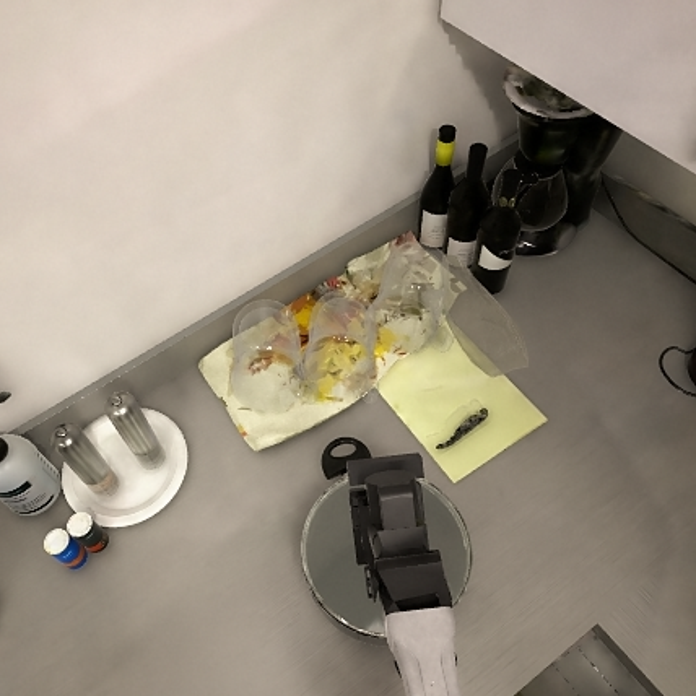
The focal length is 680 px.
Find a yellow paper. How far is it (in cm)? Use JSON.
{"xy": [449, 386], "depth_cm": 125.7}
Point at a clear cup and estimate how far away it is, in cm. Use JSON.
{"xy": [265, 342], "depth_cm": 109.8}
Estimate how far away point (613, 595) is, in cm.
103.3
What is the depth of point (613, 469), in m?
1.14
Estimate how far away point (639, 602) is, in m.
1.02
